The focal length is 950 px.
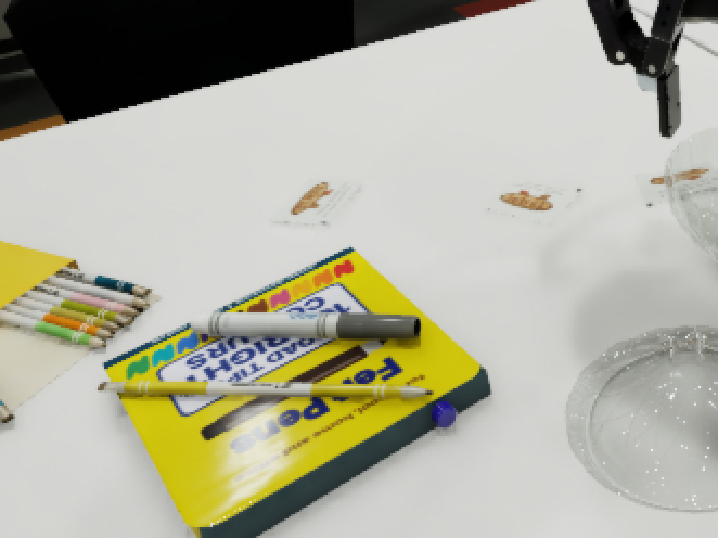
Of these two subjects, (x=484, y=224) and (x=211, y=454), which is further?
(x=484, y=224)

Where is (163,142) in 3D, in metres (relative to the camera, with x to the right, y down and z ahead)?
(-0.169, -0.117, 0.900)

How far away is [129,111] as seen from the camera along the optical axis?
3.209 feet

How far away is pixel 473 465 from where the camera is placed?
49.0cm

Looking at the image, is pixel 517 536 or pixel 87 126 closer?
pixel 517 536

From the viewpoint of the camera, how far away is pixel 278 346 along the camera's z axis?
57.7 centimetres

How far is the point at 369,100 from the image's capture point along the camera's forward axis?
2.900ft

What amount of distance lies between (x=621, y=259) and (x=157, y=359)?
28.4 cm

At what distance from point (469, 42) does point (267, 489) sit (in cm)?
59.3

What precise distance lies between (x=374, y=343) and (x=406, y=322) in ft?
0.084

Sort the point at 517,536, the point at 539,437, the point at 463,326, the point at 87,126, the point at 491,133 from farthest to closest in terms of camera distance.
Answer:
the point at 87,126, the point at 491,133, the point at 463,326, the point at 539,437, the point at 517,536

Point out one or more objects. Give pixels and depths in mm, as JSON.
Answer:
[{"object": "yellow marker box", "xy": [246, 493], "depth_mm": 491}]

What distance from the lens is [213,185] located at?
2.650ft

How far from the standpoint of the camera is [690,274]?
567 mm

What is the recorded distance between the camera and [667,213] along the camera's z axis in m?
0.625

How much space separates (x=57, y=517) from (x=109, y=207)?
329mm

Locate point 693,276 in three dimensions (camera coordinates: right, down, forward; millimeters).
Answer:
(205, 7, 564)

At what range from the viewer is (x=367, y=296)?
23.58 inches
